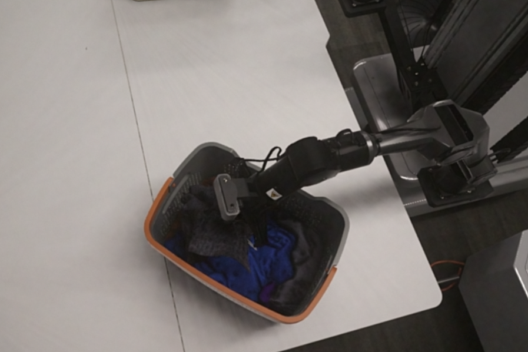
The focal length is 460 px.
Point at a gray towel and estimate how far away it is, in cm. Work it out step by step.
Pixel: (310, 245)
Edge pixels: (296, 216), (296, 307)
Size in pixels = 307 - 216 = 91 px
True size ≈ 20.6 cm
Depth = focal length · true size / size in pixels = 460 · 20.6 / 91 = 104.1 cm
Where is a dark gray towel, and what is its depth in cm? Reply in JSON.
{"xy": [221, 242], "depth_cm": 84.1}
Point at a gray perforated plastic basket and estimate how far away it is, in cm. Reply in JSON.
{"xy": [325, 222], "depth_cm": 100.5}
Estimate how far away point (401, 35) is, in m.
1.341
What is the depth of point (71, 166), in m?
1.166
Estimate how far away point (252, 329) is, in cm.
101.4
